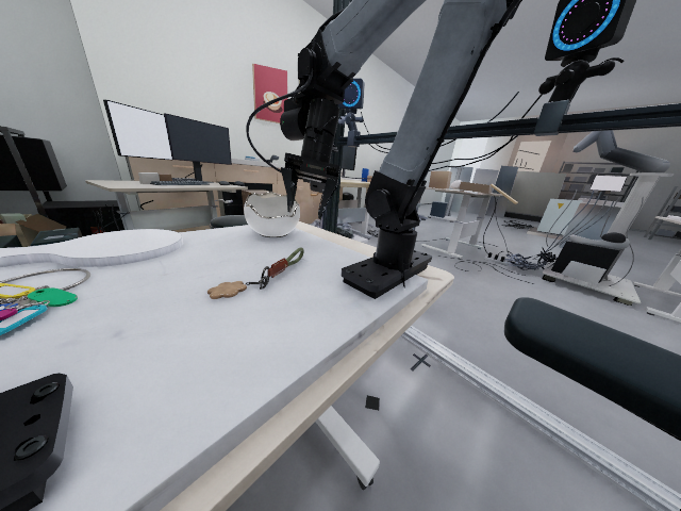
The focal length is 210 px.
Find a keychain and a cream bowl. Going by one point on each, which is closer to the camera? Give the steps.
Keychain: at (236, 287), depth ≈ 28.2 cm
Cream bowl: at (270, 211), depth ≈ 58.4 cm
Compare the depths: 28.2 < 58.4
Answer: keychain
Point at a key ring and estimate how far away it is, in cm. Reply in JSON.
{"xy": [13, 308], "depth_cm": 21.3}
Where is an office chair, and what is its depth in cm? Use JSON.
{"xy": [654, 388], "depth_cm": 13.7}
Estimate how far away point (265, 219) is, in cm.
46.7
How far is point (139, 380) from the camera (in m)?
0.161
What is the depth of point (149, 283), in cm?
28.6
